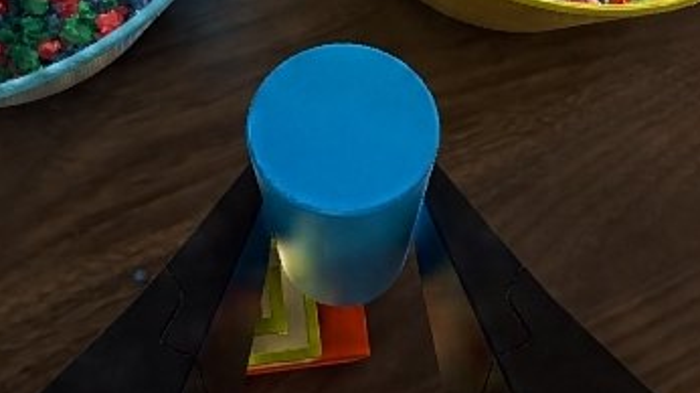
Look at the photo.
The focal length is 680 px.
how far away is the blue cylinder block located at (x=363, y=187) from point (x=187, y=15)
17.6 cm

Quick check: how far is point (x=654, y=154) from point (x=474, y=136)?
7.0 cm

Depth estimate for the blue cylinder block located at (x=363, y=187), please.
9.8 cm

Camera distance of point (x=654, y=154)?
25.8 cm

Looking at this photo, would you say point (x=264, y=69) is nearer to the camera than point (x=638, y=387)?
no

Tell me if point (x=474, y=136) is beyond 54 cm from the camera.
no

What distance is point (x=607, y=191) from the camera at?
25.2 cm

